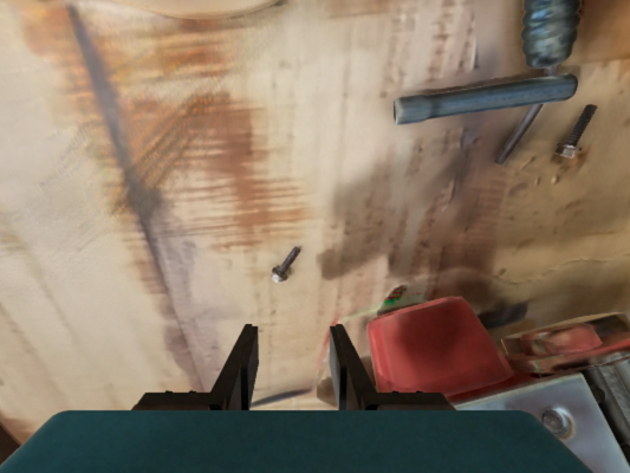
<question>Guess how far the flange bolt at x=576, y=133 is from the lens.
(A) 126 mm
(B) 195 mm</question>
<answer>(B)</answer>
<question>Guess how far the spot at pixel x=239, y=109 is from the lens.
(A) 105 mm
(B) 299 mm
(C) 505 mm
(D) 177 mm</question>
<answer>(D)</answer>
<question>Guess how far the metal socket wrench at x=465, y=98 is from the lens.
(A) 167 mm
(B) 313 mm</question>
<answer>(A)</answer>
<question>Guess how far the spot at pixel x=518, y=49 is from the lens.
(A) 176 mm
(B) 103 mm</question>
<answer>(A)</answer>
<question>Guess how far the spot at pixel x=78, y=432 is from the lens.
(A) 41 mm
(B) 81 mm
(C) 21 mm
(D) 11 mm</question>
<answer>(B)</answer>
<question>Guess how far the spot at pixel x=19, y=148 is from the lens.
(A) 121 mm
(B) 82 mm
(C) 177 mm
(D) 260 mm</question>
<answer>(C)</answer>
